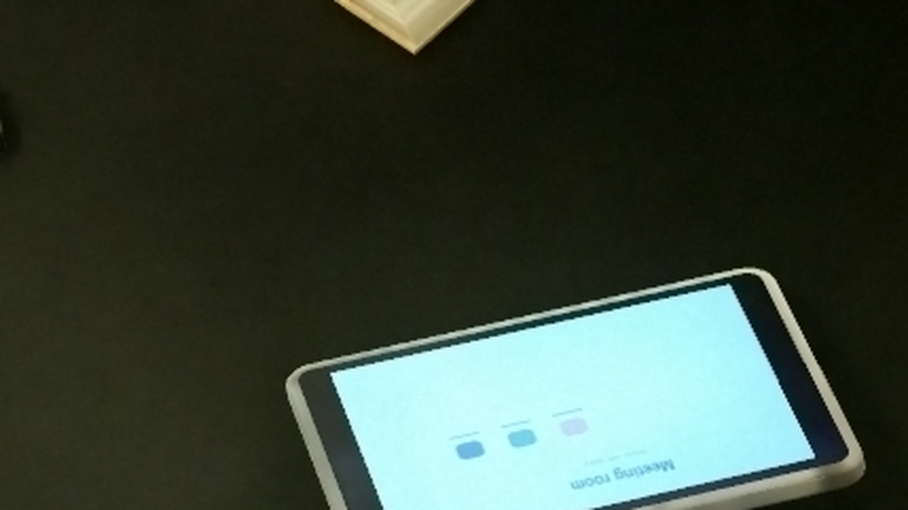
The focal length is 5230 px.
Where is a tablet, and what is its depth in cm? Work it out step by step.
Position in the image: (583, 415)
Opposite edges: (326, 496), (827, 384)
Apparent size = √((827 − 326)² + (496 − 384)²) = 513 px
Actual size ≈ 26.4 cm
Distance = focal length × actual size ÷ apparent size = 5230 × 26.4 ÷ 513 = 269.1 cm
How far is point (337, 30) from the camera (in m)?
2.886
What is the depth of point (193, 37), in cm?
288.5
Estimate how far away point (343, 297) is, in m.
2.784
